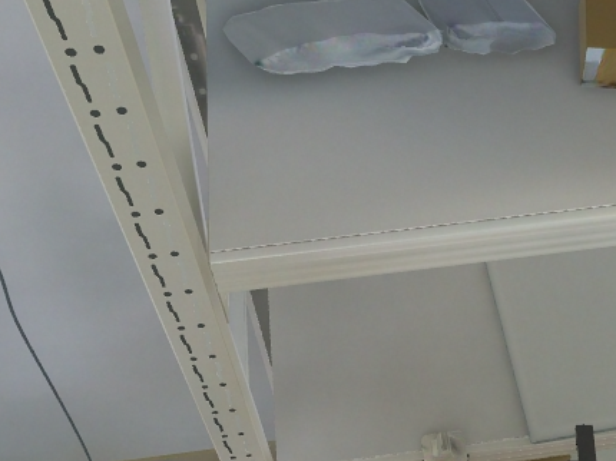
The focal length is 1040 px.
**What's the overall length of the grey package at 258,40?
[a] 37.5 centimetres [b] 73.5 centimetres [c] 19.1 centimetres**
c

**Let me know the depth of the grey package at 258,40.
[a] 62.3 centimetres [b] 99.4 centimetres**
b

